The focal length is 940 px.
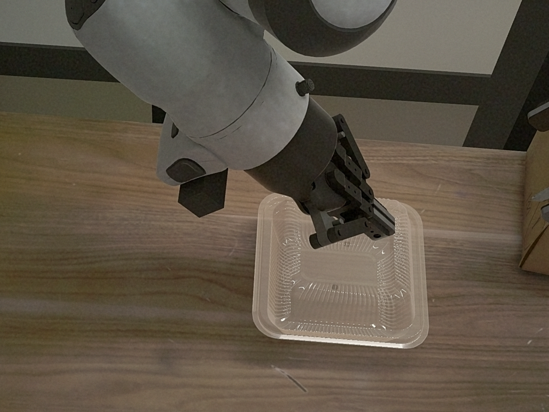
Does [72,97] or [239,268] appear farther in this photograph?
[72,97]

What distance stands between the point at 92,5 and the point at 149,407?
0.361 m

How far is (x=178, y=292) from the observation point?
33.67 inches

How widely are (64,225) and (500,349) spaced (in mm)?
417

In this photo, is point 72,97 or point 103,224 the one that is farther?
point 72,97

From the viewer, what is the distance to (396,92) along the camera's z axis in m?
2.161

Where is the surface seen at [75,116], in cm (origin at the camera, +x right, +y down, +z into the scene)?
(-43.5, -19.6, 206.8)

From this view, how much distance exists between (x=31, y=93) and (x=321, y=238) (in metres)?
1.513

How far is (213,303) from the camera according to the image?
2.796 ft

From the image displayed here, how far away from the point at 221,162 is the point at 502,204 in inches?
14.89

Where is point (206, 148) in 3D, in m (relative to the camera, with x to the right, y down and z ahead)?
(-0.048, -0.041, 0.671)

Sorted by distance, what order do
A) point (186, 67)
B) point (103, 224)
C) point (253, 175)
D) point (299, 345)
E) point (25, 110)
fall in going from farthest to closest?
point (25, 110), point (103, 224), point (299, 345), point (253, 175), point (186, 67)

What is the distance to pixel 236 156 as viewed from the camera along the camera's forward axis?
66.9 cm

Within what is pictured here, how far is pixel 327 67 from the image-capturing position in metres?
2.093

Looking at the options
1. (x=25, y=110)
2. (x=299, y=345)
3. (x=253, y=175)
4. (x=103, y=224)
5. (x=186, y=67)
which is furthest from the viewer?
(x=25, y=110)

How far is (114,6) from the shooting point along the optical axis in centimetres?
57.1

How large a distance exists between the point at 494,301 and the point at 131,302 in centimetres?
33.5

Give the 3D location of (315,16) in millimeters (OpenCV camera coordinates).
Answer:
(24, -108, 540)

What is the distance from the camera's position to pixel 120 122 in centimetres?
96.1

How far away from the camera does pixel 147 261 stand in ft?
2.858

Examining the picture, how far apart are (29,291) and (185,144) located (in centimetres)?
25.1

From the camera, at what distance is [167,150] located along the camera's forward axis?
710 mm

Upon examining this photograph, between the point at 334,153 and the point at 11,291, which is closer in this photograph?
the point at 334,153
